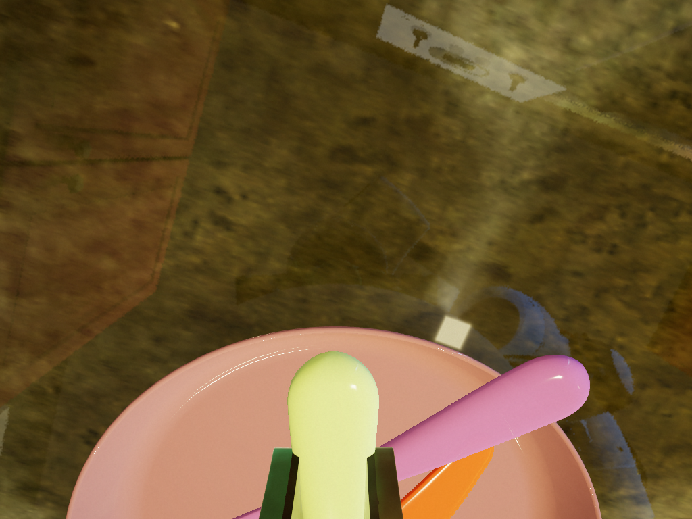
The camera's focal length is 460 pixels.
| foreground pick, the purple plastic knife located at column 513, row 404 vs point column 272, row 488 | Point column 272, row 488. |
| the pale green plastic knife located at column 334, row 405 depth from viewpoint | 4 inches. |
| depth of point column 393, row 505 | 4 inches. |
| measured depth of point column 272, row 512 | 4 inches. |
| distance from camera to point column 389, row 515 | 4 inches. |
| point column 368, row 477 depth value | 4 inches. |
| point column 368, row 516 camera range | 4 inches. |
